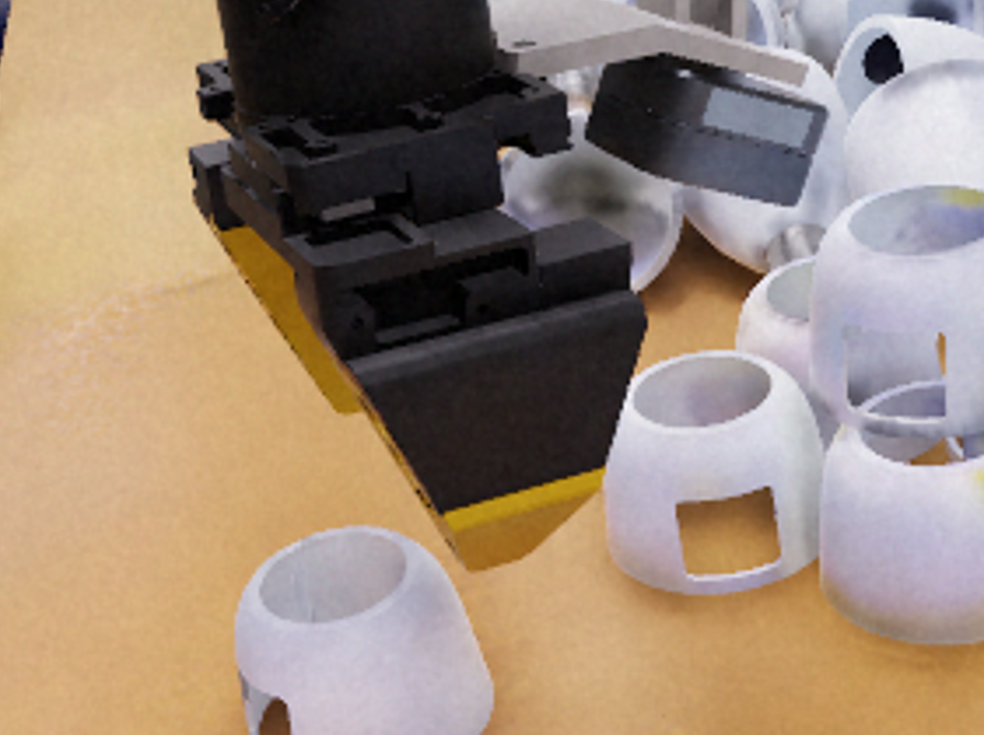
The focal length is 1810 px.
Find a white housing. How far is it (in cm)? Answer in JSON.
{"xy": [383, 680], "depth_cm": 44.9}
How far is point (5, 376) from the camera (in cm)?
71.9
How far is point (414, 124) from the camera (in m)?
0.361
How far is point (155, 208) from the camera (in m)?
0.838
